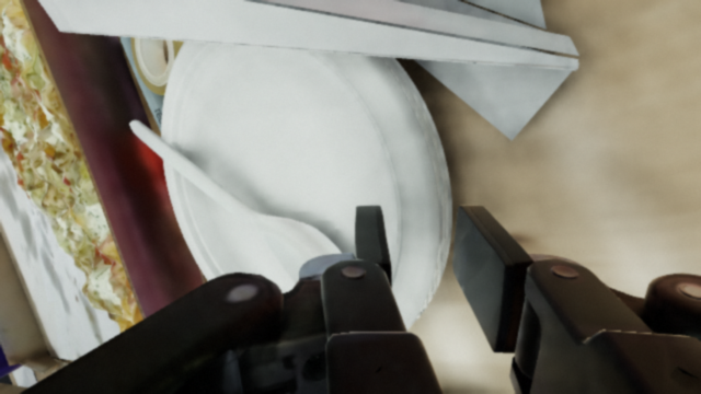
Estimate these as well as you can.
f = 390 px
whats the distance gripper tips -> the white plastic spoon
About 7.8 cm from the white plastic spoon.
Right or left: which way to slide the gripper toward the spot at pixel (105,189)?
Should be left.
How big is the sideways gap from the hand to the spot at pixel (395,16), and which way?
It's 0.7 cm to the left.
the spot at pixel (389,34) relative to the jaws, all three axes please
0.9 cm to the left, 5.6 cm up and 0.7 cm forward, relative to the hand.
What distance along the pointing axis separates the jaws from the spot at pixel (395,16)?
Around 0.9 cm to go.
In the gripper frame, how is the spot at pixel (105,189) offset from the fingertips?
In the gripper's frame, the offset from the fingertips to the spot at pixel (105,189) is 15.3 cm to the left, 1.6 cm down and 9.6 cm forward.
